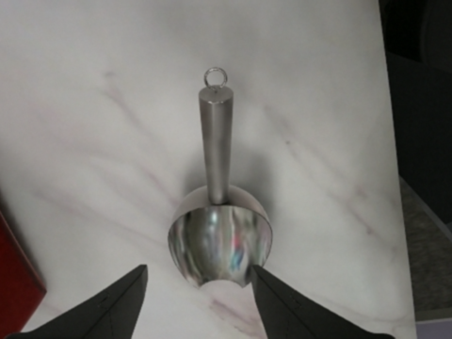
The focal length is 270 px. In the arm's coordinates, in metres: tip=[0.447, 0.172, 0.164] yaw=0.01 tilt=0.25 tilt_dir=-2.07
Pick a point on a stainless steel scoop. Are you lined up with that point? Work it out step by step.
Stainless steel scoop: at (231, 232)
Going straight down, the gripper lands at: (209, 198)
Gap right in the image ≈ 0.021 m
Gap up in the image ≈ -0.087 m
Image right, in the arm's axes = (cos(yaw), sin(yaw)) = (cos(0.01), sin(0.01)) = (1.000, 0.010)
Image up, in the arm's axes = (-sin(yaw), cos(yaw)) = (-0.010, 1.000)
Move = gap right × image right + gap up × image up = 0.021 × (1.000, 0.010) + (-0.087) × (-0.010, 1.000) = (0.022, -0.087) m
New position = tip + move = (0.447, 0.172) + (0.022, -0.087) = (0.469, 0.085) m
Length of the move = √(0.022² + (-0.087)²) = 0.090 m
Lined up (within 0.02 m)? 0.090 ≥ 0.02, so no
